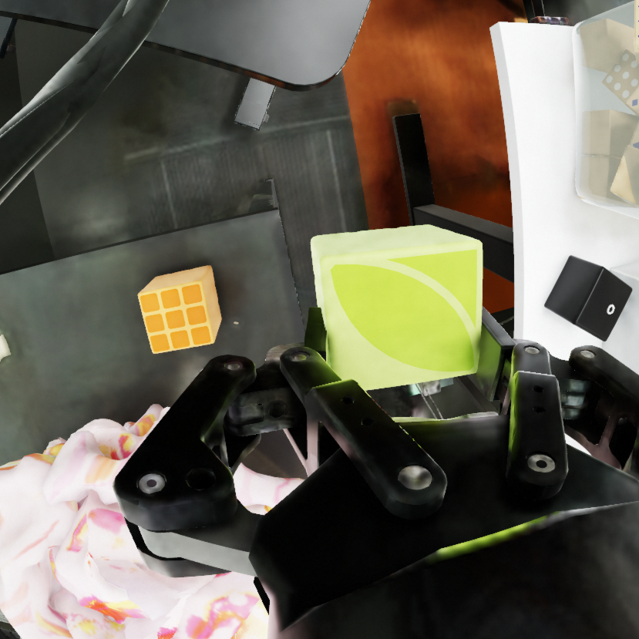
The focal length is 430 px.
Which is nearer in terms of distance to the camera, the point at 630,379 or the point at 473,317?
the point at 630,379

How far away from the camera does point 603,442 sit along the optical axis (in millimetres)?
105

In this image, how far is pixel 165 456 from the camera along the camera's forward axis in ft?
0.266

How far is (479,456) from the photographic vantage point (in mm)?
84

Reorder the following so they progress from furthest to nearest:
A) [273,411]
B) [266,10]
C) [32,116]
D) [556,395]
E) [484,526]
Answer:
1. [266,10]
2. [273,411]
3. [556,395]
4. [484,526]
5. [32,116]

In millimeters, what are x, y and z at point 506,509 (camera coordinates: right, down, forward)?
(35, 37, 70)

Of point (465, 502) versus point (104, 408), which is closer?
point (465, 502)

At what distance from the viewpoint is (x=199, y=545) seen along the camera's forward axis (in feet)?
0.240

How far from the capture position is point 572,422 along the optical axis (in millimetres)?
122

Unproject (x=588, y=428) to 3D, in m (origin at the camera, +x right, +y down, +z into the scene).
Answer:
(0.086, 0.038, 0.117)

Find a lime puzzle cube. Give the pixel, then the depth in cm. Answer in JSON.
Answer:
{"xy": [398, 321], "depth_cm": 14.1}

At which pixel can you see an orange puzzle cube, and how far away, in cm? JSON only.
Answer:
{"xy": [164, 301], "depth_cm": 32.1}

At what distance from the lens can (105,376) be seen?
1.319ft

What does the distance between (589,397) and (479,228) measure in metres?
0.691

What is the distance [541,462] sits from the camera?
7.4 cm

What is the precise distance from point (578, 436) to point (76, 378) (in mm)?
441

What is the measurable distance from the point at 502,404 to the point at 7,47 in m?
1.317

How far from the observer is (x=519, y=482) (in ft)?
0.234

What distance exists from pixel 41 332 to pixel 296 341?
26.6cm
